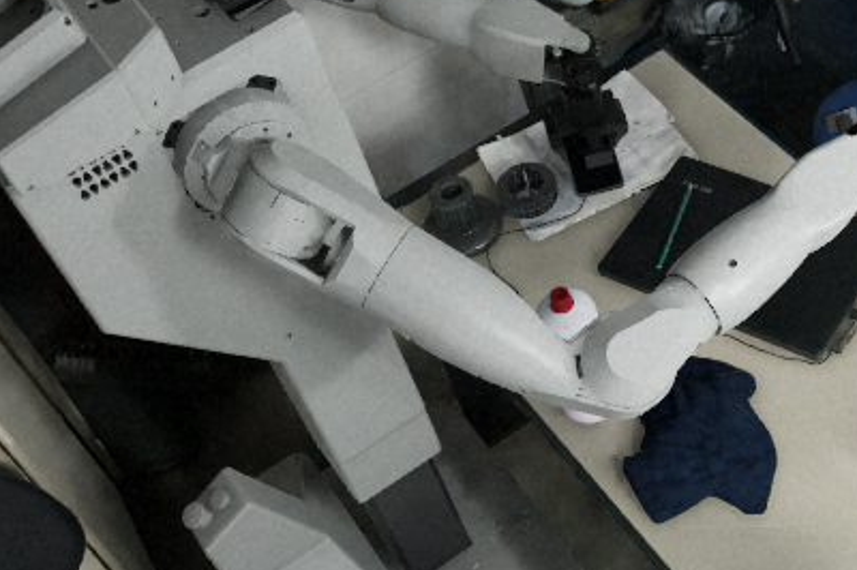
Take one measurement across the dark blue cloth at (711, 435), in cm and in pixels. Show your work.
Physical span ~ 17.5 cm
Endpoints: (641, 443), (767, 430)
Span in the image = sqrt((767 - 641)**2 + (443 - 430)**2) = 127 px
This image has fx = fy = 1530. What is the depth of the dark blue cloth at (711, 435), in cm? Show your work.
Distance from the camera = focal length * physical span / span in the image = 1530 * 17.5 / 127 = 210.8 cm
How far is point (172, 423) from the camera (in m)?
3.245
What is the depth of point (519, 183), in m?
2.478
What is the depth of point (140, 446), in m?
3.220
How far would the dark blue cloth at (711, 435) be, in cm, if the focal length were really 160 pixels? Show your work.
Distance from the camera = focal length * physical span / span in the image = 160 * 17.5 / 127 = 22.0 cm
